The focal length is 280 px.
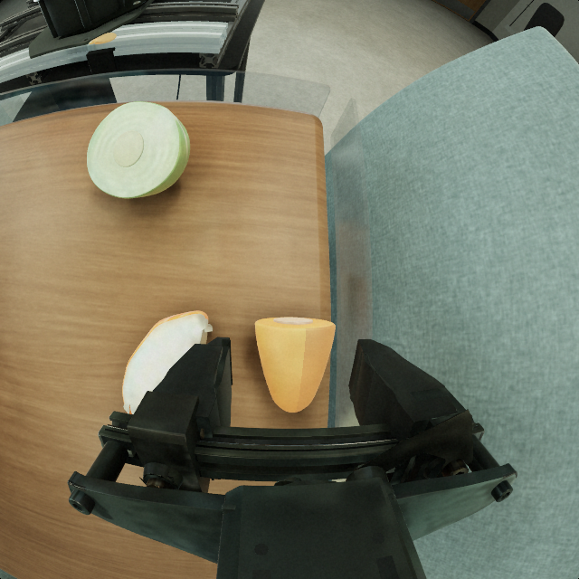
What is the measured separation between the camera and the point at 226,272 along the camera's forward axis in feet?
0.472

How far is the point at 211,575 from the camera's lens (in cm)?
10.3

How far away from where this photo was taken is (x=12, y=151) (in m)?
0.124

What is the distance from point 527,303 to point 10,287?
0.303 meters

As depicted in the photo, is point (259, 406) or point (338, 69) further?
point (338, 69)

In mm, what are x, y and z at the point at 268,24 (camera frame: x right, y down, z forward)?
(-125, -1557, 1134)

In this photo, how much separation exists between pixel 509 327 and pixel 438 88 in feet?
0.630

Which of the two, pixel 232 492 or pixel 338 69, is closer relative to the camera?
pixel 232 492

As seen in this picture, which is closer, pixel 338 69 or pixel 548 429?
pixel 548 429

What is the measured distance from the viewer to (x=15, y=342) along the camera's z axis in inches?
4.24

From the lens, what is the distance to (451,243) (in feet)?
0.532

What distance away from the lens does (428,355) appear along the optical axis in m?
0.169

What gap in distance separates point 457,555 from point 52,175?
37.5 centimetres

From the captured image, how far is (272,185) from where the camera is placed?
0.160m

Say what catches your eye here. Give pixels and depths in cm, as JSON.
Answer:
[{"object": "halved green vegetable", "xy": [122, 156], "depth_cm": 11.2}]

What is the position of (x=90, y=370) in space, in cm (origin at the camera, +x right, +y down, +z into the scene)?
(-10.5, 4.2, 11.8)

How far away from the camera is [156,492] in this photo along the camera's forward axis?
0.036 meters

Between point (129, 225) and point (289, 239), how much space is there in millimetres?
91
